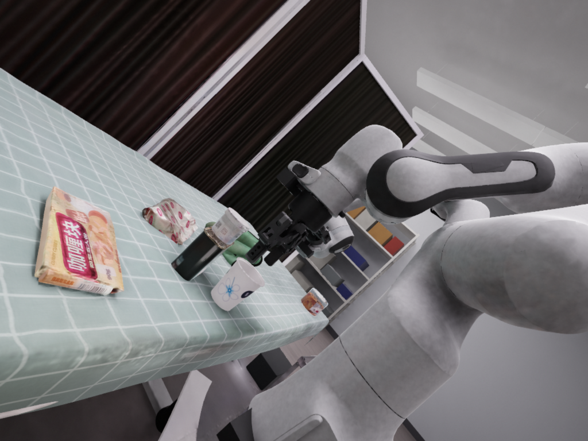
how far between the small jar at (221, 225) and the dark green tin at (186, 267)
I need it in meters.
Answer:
0.092 m.
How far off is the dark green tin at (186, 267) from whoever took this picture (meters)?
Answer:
0.485 m.
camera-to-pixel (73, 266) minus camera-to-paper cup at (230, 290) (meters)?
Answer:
-0.213 m.
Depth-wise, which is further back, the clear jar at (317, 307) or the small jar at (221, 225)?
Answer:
The clear jar.
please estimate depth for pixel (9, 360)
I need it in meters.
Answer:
0.209 m.
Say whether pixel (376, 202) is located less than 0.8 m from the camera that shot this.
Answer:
Yes.
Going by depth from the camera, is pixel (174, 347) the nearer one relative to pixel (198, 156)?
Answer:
Yes.
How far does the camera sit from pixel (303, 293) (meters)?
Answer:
1.203 m.
